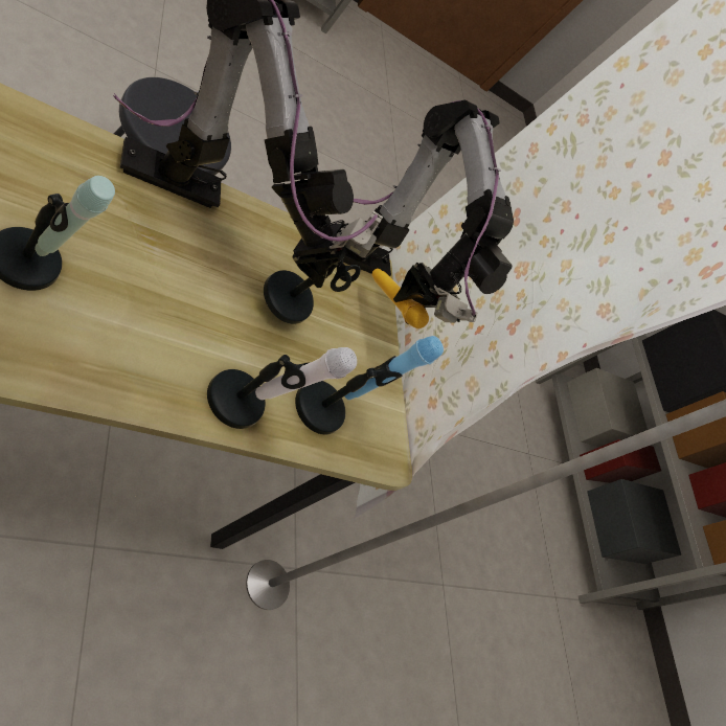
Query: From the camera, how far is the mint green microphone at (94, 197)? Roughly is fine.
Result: 0.9 meters
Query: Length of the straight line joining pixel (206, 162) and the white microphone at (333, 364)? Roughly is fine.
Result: 0.5 meters
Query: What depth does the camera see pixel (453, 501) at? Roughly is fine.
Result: 2.6 meters
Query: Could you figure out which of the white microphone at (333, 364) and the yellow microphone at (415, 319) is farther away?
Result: The yellow microphone
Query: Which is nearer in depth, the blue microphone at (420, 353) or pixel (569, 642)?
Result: The blue microphone at (420, 353)
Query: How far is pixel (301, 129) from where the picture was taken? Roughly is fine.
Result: 1.2 meters
